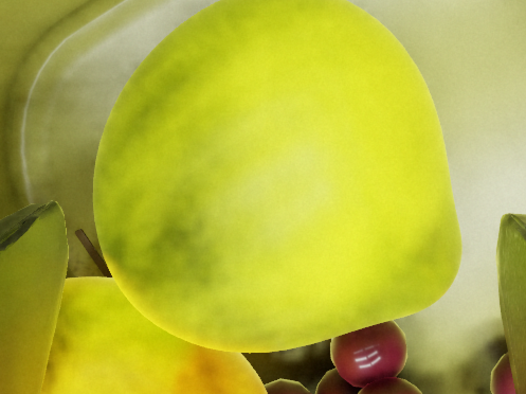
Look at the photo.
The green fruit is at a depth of 11.6 cm.
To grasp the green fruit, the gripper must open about 6.3 cm.
